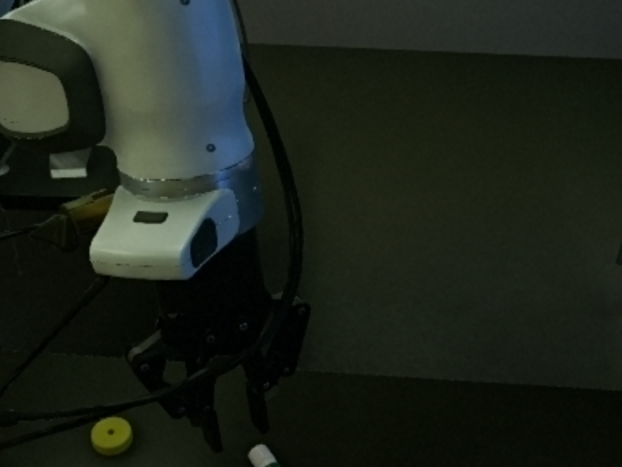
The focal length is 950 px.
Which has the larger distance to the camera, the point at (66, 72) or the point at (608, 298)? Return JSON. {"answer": "point at (608, 298)"}
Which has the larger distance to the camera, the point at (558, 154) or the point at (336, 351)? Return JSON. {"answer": "point at (558, 154)"}
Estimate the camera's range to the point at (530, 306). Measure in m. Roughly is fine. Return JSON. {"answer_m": 2.0}
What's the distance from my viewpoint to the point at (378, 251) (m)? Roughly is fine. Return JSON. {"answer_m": 2.1}
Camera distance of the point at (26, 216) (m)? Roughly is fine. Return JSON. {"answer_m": 1.9}
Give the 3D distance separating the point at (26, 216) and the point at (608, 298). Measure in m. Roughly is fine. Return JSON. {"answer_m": 1.2}
